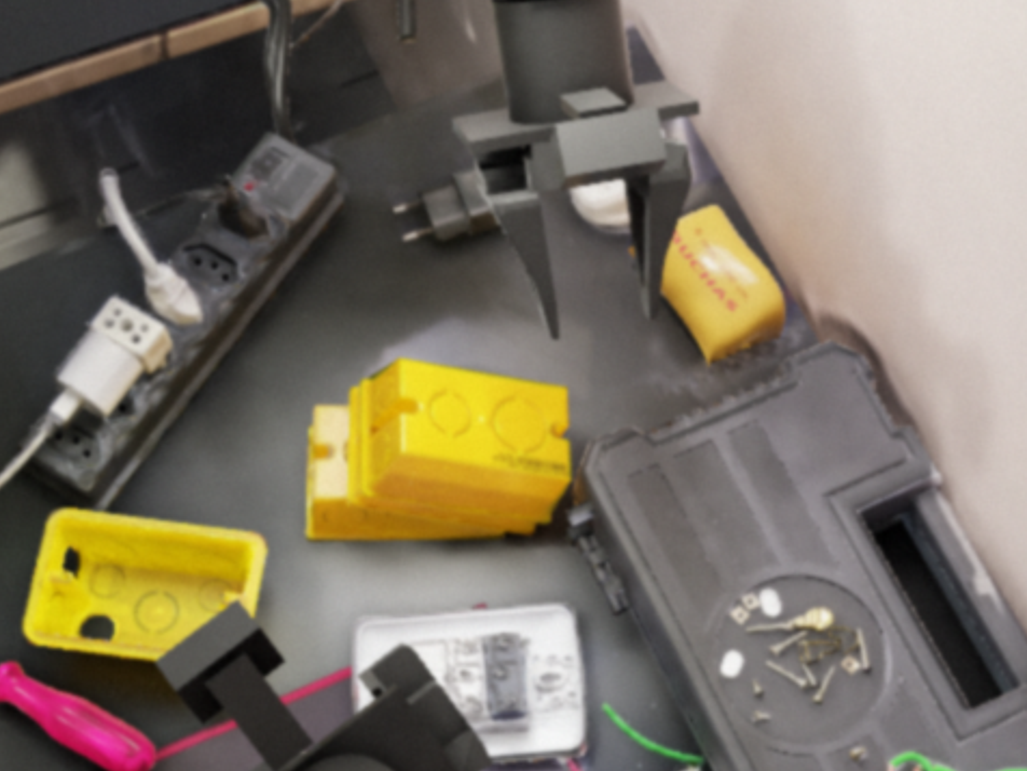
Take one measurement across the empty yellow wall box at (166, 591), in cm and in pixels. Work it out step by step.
Actual size ~ 11.7 cm
Edges: (34, 574), (256, 603)
Apparent size = sqrt((256 - 34)**2 + (603 - 574)**2) = 224 px
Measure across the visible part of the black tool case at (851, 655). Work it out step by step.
Actual size ~ 18.0 cm
Edges: (696, 736), (996, 581)
Apparent size = sqrt((996 - 696)**2 + (736 - 581)**2) = 338 px
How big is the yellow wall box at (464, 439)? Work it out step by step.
Actual size ~ 11.2 cm
Edges: (358, 424), (569, 455)
Apparent size = sqrt((569 - 358)**2 + (455 - 424)**2) = 213 px
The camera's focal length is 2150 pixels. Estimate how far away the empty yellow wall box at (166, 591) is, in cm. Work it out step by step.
Distance = focal length * actual size / apparent size = 2150 * 11.7 / 224 = 112.3 cm
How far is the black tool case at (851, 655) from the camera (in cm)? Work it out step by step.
Distance = focal length * actual size / apparent size = 2150 * 18.0 / 338 = 114.5 cm
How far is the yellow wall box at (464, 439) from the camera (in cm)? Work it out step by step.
Distance = focal length * actual size / apparent size = 2150 * 11.2 / 213 = 113.1 cm
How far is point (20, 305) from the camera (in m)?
1.231
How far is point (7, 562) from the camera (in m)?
1.168
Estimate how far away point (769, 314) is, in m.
1.202
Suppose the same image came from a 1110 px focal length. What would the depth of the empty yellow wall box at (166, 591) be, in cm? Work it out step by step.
Distance = focal length * actual size / apparent size = 1110 * 11.7 / 224 = 58.0 cm
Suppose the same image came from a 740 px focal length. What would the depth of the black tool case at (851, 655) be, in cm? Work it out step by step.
Distance = focal length * actual size / apparent size = 740 * 18.0 / 338 = 39.4 cm
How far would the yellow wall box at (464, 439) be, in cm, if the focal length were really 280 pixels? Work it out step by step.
Distance = focal length * actual size / apparent size = 280 * 11.2 / 213 = 14.7 cm
